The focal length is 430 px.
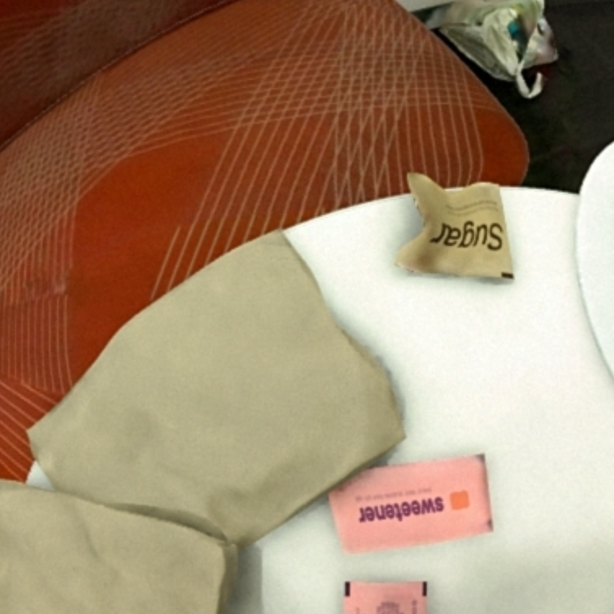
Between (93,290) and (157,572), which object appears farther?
(93,290)

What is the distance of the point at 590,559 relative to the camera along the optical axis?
0.136 metres

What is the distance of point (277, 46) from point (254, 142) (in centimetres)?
17.5

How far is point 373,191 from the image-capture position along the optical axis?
46.8 centimetres

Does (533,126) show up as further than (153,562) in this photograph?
Yes

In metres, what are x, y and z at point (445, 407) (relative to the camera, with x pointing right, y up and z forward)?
(0.055, -0.040, 0.162)

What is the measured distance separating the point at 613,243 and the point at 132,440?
0.234 metres

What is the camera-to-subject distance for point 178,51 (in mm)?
569

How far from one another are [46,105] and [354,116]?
0.539 metres

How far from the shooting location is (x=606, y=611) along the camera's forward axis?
12.8 cm

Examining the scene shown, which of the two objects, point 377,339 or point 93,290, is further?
point 93,290

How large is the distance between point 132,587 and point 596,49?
1.644m

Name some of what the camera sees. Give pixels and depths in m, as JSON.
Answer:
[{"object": "bag", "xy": [497, 17], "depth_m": 0.751}, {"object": "beige napkin", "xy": [236, 370], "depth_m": 0.167}, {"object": "brown sugar packet", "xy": [464, 240], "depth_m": 0.170}]

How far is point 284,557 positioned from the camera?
157 millimetres

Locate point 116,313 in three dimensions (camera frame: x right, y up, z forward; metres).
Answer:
(-0.225, -0.004, 0.477)

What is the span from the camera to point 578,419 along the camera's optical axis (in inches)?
5.99

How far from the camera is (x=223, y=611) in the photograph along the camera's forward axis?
0.138 metres

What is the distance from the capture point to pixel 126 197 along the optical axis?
1.681 feet
